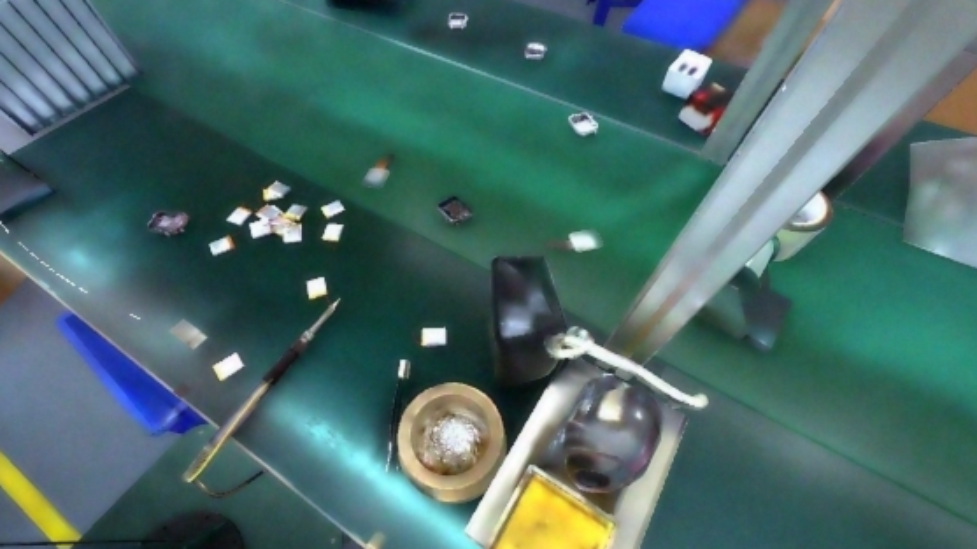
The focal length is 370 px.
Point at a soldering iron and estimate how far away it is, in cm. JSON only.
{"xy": [220, 441], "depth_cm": 37.4}
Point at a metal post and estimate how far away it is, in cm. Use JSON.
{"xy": [811, 148], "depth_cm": 17.7}
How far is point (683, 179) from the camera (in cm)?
55.7
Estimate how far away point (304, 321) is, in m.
0.45
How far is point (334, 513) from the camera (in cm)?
35.4
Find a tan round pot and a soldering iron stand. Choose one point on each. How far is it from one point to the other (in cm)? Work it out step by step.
Tan round pot: pixel (449, 463), depth ≈ 34.4 cm
Soldering iron stand: pixel (604, 430), depth ≈ 21.6 cm
Offset across the image ≈ 11.9 cm
Depth offset = 34.4 - 21.6 = 12.8 cm
Total distance = √(offset across the image² + depth offset²) = √(11.9² + 12.8²) = 17.5 cm
